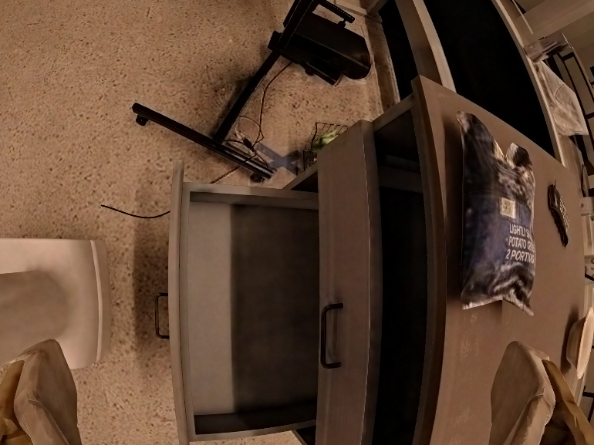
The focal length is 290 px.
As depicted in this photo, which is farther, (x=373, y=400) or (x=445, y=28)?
(x=445, y=28)

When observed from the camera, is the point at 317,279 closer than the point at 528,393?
No

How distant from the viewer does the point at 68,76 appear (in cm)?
84.8

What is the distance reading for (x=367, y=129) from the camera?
0.370m

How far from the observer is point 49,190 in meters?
0.786

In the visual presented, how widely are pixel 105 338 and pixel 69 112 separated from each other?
862 millimetres

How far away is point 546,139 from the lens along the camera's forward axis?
718 mm

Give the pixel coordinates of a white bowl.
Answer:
[579,335]

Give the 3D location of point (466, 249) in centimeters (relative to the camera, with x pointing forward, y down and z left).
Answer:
(21.9, 2.1, -14.4)

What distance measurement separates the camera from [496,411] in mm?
76

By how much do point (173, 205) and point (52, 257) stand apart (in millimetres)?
412

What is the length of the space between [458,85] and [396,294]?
1.094m

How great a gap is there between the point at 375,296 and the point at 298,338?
374mm

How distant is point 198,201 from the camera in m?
0.605

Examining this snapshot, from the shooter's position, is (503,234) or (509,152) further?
(509,152)

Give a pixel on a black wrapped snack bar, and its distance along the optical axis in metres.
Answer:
[554, 200], 0.364 metres

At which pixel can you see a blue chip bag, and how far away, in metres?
(511,184), 0.221 metres

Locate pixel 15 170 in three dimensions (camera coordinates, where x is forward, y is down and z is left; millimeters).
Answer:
(729, -219, 1065)

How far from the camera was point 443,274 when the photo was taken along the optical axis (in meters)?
0.237

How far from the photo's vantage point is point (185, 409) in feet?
1.477
